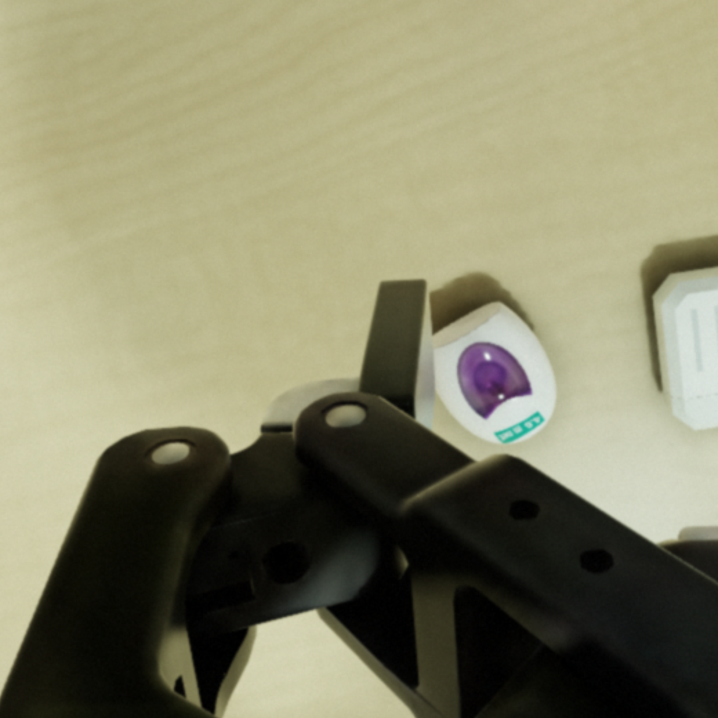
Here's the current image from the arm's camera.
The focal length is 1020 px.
Q1. Does the camera see the small white container @ (471, 355) from a shorter distance than the surface at (25, 677)?
[A] No
[B] Yes
A1. [A]

Q2. What's the range from the camera to the surface at (196, 576)?
[A] 117mm
[B] 79mm
[C] 36mm
[D] 54mm
A2. [A]

Q3. Which one is more in the foreground, the surface at (663, 702) or the surface at (595, 6)?
[A] the surface at (595, 6)
[B] the surface at (663, 702)
A3. [B]

Q4. Has the surface at (598, 408) got more than 300mm of space between it and the camera?
[A] Yes
[B] No
A4. [A]

Q5. How far is the white earbud case @ (704, 322) from where the picture was taken?
[A] 335mm
[B] 543mm
[C] 881mm
[D] 206mm
A5. [A]

Q6. How far is the white earbud case @ (704, 322) away from the small white container @ (471, 355)?
[A] 28mm
[B] 17mm
[C] 79mm
[D] 47mm
A6. [C]

